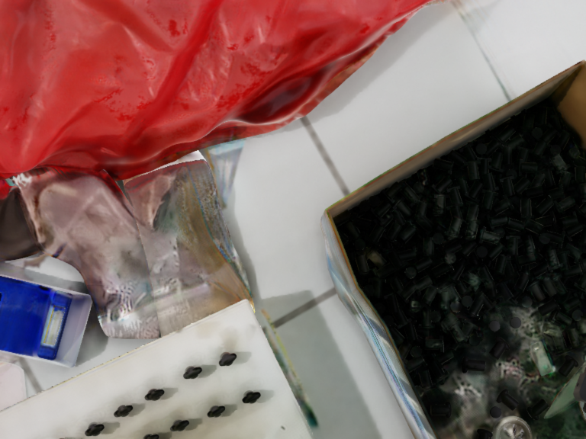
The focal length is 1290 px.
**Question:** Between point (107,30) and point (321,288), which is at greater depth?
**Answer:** point (321,288)

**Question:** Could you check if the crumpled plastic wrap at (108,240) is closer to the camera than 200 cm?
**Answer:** yes

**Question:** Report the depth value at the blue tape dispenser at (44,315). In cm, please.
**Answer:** around 100.8 cm

